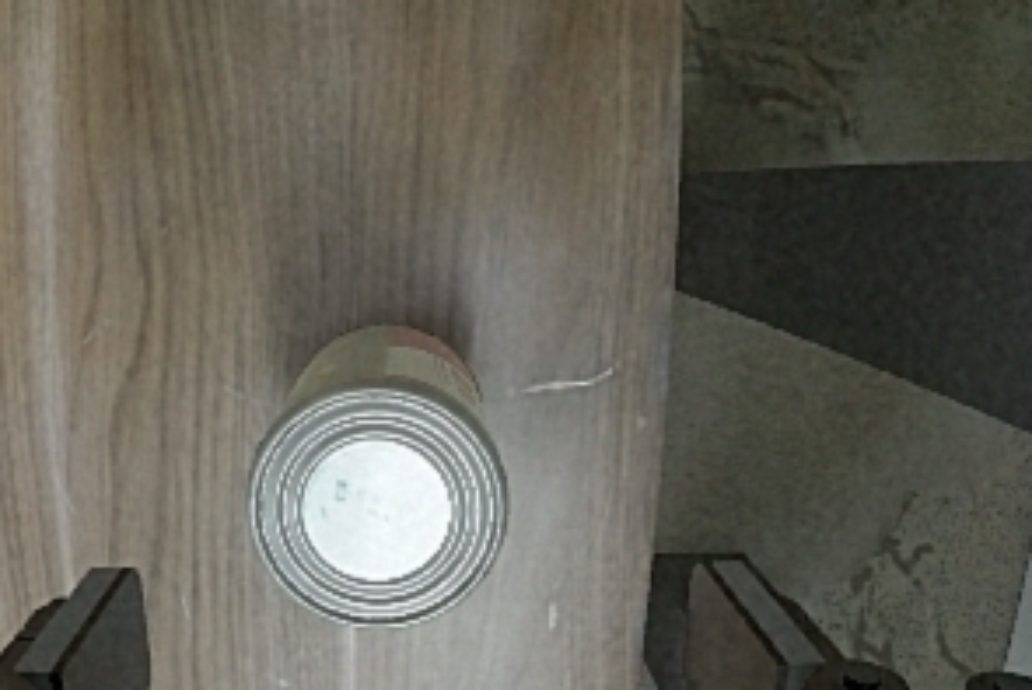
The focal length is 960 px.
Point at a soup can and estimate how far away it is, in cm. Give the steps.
Position in the image: (337, 481)
Opposite edges: (248, 520), (496, 441)
Span in pixels = √((496 - 248)² + (520 - 441)²) = 260 px
Actual span ≈ 6.3 cm
Depth = focal length · actual span / span in pixels = 960 · 6.3 / 260 = 23.3 cm
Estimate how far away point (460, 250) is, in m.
0.315
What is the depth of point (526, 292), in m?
0.319
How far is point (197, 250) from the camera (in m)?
0.314
